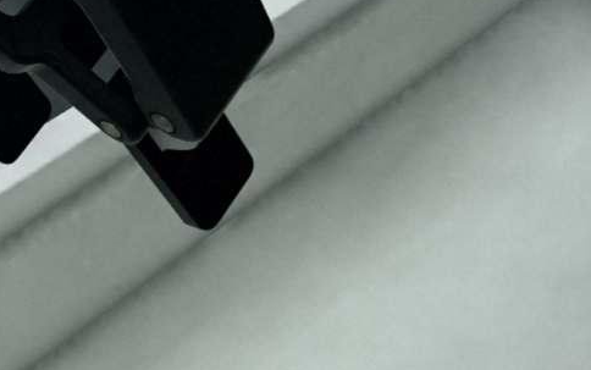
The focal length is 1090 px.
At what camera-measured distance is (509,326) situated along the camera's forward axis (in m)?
0.562

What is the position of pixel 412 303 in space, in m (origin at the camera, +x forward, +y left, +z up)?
(0.563, -0.060, -0.061)

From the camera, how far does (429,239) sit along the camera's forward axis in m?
0.591

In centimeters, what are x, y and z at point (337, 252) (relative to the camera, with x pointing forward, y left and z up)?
(57.9, -2.2, -3.6)

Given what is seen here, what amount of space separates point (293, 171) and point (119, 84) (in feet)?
1.302

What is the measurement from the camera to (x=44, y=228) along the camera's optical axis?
17.83 inches

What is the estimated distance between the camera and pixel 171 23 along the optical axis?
0.596ft

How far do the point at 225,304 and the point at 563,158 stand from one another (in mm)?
226

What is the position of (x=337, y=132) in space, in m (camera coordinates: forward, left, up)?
(0.621, -0.024, 0.030)

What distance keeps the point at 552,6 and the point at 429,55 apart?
0.398 feet

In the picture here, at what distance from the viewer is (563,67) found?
0.692m

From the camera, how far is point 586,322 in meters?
0.569

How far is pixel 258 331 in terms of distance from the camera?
1.775ft

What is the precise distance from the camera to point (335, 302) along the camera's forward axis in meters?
0.558

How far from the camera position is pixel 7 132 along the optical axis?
0.288 m
